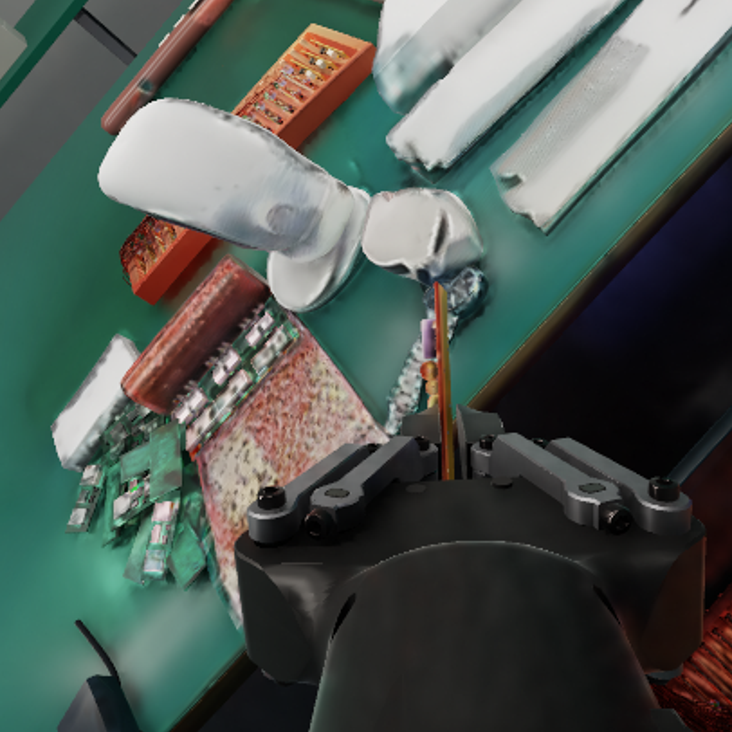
1. how far apart the point at (554, 316) and the point at (729, 114)
(in inches) Reply in plain English.
Straight line: 6.5 inches.
2. Camera-wise, the point at (354, 222) or the point at (729, 114), which is closer? Reply in plain English.
The point at (729, 114) is closest.
3. Could you check if the point at (543, 11) is closer to the camera than 30 inches? Reply YES or NO.
YES.
4. What is the depth value of the point at (64, 604) in inches? Reply in plain English.
It's roughly 22.4 inches from the lens.
5. Taking the point at (554, 316) as the closer one, how much farther is the point at (345, 280) in inches? Reply in plain English.
Estimated 5.1 inches.
6. the point at (635, 321) further than 20 inches from cam
Reply YES or NO.
YES.
7. The point at (345, 280) to the point at (543, 11), how far in inches? Reply in plain English.
Around 11.1 inches.
